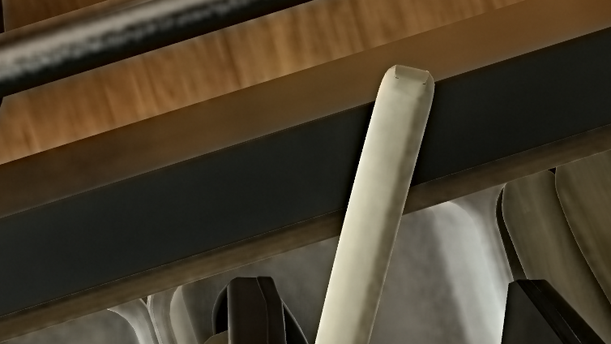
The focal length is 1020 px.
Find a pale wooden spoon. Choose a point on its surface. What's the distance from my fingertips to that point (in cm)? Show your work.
Where the fingertips would meet: at (383, 329), depth ≈ 16.9 cm
Pale wooden spoon: at (369, 224), depth ≈ 19.4 cm
Ahead = object depth - fingertip depth = 19.4 - 16.9 = 2.5 cm
Right of the fingertips ≈ 0.1 cm
Down from the fingertips ≈ -1.5 cm
Total distance = √(ahead² + right² + down²) = √(2.5² + 0.1² + (-1.5)²) = 2.9 cm
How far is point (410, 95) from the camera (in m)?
0.180
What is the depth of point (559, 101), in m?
0.203
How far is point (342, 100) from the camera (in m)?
0.221
